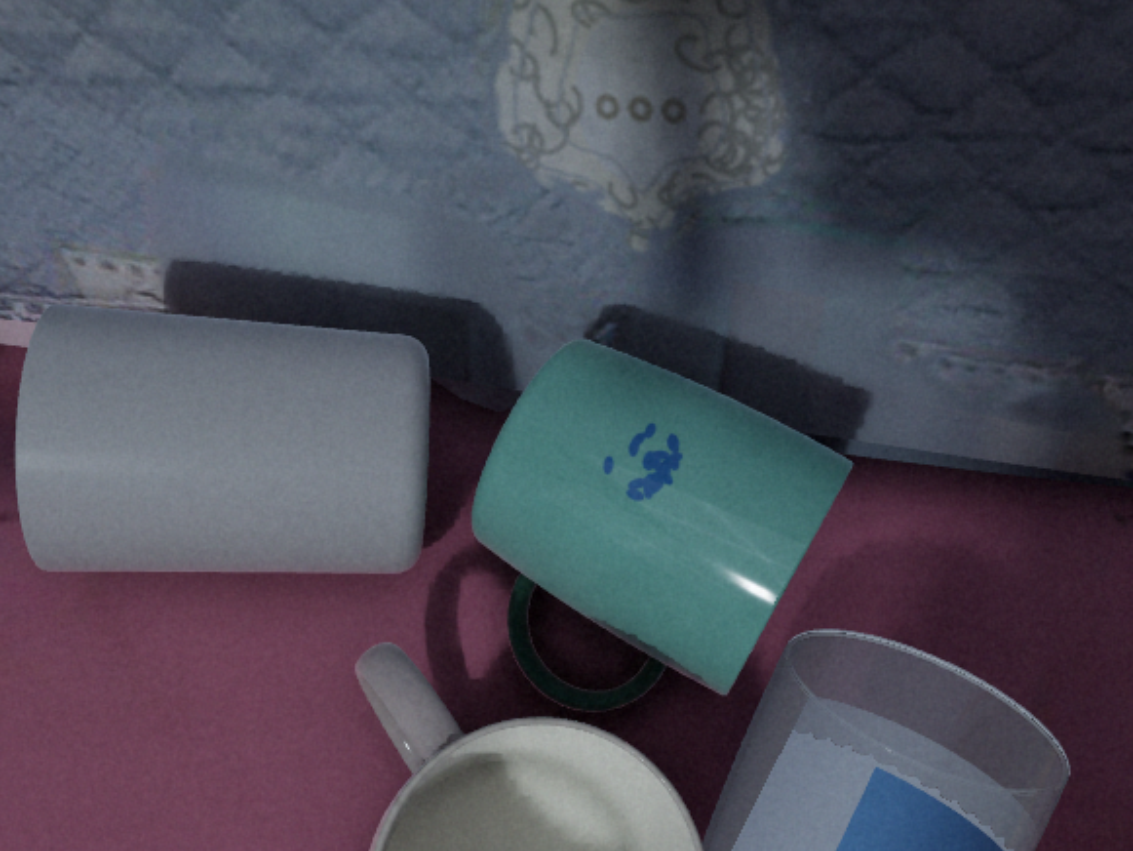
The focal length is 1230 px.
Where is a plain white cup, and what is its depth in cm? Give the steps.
Location: (314, 428)
Opposite edges: (15, 437), (428, 440)
Apparent span = √((428 − 15)² + (440 − 437)²) = 413 px
True span ≈ 11.2 cm
Distance from the camera = focal length × true span / apparent span = 1230 × 11.2 / 413 = 33.4 cm
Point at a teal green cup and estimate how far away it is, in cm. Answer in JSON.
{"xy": [675, 572], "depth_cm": 34.0}
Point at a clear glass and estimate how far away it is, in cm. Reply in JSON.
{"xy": [876, 791], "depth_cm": 32.9}
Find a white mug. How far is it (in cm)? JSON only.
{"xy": [502, 840], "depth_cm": 38.0}
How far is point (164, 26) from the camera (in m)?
0.388
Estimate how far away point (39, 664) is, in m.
0.396
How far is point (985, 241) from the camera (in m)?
0.397
